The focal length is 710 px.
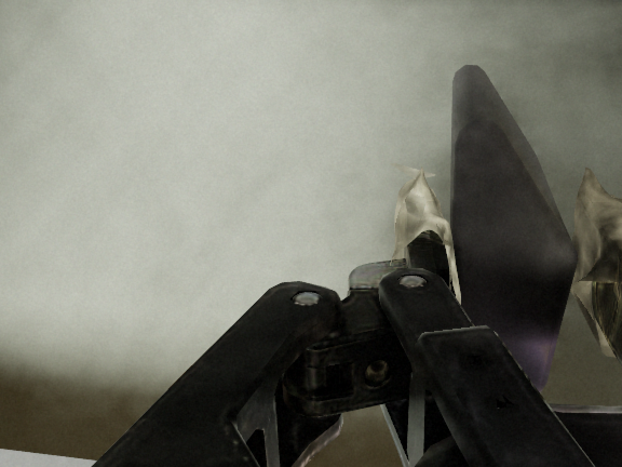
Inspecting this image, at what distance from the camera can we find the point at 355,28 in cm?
26.1

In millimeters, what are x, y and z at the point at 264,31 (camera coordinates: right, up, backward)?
(-17, 75, -263)

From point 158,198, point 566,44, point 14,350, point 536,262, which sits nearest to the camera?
point 536,262

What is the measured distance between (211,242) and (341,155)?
0.07 metres

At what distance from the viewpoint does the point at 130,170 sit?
28.7 cm

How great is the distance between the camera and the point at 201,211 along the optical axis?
0.29 meters

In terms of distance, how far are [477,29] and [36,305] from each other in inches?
8.55

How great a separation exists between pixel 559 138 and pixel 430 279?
6.71 inches

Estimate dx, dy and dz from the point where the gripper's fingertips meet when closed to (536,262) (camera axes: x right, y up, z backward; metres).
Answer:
(0.000, -0.009, 0.029)

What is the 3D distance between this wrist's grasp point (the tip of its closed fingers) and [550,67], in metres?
0.12

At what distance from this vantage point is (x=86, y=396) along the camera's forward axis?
1.076 feet

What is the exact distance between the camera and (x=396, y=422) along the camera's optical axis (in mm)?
124

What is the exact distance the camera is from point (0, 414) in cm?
33.5

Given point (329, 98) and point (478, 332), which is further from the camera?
point (329, 98)

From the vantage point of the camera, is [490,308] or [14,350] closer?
[490,308]

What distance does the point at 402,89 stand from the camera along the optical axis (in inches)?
10.53

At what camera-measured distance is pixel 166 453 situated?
86mm

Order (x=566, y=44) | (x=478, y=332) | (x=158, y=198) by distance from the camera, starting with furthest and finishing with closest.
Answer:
(x=158, y=198) > (x=566, y=44) > (x=478, y=332)

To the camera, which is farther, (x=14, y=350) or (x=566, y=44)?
(x=14, y=350)

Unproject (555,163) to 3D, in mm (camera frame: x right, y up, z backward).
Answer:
(95, 27, -274)

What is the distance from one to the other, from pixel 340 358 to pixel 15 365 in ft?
0.83

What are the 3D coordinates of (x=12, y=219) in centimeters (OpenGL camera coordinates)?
(-12.5, 0.6, -29.8)

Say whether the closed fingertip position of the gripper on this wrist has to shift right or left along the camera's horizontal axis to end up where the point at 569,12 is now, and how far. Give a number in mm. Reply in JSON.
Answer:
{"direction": "right", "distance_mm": 48}

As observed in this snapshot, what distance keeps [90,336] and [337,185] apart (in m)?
0.13

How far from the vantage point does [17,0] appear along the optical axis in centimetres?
26.5

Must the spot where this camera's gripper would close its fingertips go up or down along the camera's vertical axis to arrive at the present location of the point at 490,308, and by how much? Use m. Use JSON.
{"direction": "down", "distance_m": 0.019}
